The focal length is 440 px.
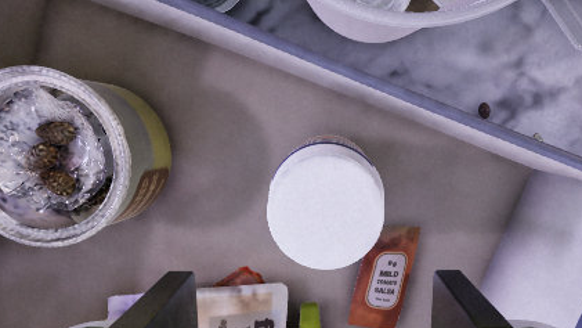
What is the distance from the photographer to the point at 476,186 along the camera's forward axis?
25.6 centimetres

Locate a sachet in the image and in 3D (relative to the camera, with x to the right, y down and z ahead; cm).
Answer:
[379, 309], at (5.5, 9.0, 26.2)

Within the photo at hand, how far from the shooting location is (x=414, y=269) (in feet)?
0.872

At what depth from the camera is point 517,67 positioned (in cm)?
25.0

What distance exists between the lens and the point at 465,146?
25.5cm

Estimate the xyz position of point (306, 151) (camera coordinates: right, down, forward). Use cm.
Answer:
(0.7, -0.5, 19.4)

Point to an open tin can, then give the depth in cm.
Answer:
(114, 190), 21.8 cm

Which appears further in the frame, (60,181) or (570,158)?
(60,181)

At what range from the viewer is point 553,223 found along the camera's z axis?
8.28 inches

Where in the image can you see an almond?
[65, 186]

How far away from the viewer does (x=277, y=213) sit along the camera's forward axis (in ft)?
0.570

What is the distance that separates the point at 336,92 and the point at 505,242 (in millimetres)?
135

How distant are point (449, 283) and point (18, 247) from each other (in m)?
0.283

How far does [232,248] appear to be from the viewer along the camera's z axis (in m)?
0.276

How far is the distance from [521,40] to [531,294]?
143 millimetres

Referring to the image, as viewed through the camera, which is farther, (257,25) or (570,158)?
(257,25)

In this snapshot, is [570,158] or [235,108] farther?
[235,108]

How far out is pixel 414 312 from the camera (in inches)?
10.58

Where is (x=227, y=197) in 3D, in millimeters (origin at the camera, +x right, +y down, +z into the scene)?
(-39, 21, 273)

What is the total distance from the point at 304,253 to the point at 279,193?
0.027m
